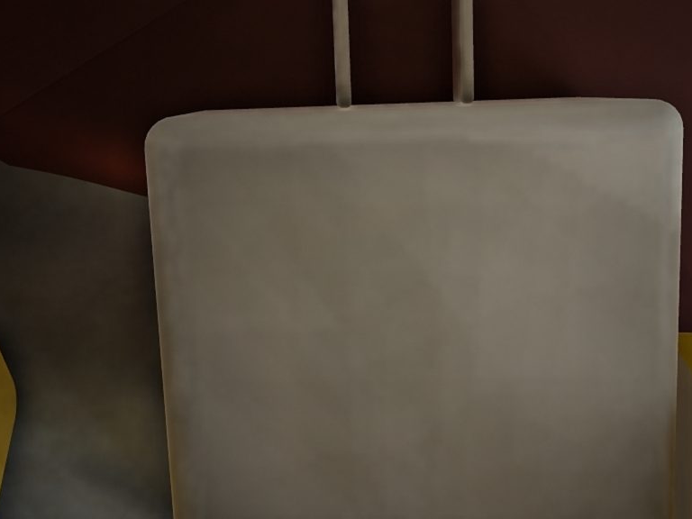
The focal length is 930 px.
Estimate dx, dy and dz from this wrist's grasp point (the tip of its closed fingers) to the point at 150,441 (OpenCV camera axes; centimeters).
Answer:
(-2.1, 1.1, 0.9)

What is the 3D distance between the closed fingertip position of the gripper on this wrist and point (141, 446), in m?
0.03

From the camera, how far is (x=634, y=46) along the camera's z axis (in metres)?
0.11

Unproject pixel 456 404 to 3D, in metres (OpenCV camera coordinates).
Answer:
(0.010, 0.014, 0.088)

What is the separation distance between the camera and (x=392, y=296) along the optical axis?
0.280 ft

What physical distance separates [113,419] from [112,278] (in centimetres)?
1.8

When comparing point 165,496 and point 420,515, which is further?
point 165,496

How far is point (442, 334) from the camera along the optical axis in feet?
0.28

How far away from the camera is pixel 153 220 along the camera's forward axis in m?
0.09

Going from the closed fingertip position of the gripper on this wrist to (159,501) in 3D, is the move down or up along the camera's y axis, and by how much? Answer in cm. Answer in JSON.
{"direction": "down", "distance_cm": 1.9}

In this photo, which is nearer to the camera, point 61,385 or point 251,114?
point 251,114

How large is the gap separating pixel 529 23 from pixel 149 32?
45 millimetres

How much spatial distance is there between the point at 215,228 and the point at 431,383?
0.03m

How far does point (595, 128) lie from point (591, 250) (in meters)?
0.01

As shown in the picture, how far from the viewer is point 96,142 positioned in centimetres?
11.2

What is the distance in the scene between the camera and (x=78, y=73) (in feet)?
0.36

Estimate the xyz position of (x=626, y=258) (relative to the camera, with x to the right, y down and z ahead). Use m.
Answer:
(0.026, 0.000, 0.086)

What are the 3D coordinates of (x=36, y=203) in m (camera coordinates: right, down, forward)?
(-0.036, -0.006, 0.109)

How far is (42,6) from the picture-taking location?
109 millimetres

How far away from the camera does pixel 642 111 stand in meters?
0.08

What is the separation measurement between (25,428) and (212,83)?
0.05 m

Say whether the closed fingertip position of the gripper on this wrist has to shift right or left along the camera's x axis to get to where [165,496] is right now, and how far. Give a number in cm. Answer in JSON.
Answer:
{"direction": "left", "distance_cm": 2.0}

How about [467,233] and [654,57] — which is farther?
[654,57]

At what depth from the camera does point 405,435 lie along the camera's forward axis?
8.8 cm

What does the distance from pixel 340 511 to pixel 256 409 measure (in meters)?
0.01
